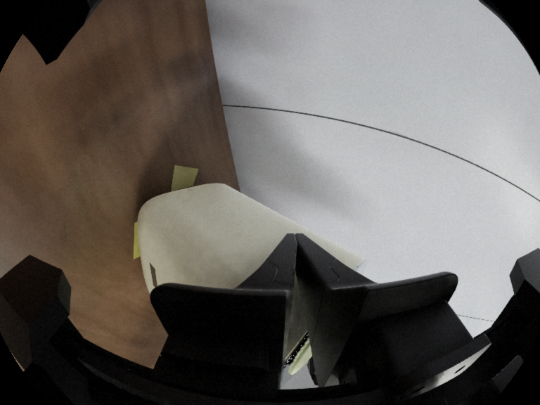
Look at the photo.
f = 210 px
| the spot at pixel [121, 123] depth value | 13.5 cm |
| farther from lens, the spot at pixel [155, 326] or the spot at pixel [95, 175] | the spot at pixel [155, 326] |
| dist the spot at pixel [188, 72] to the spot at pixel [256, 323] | 23.1 cm |
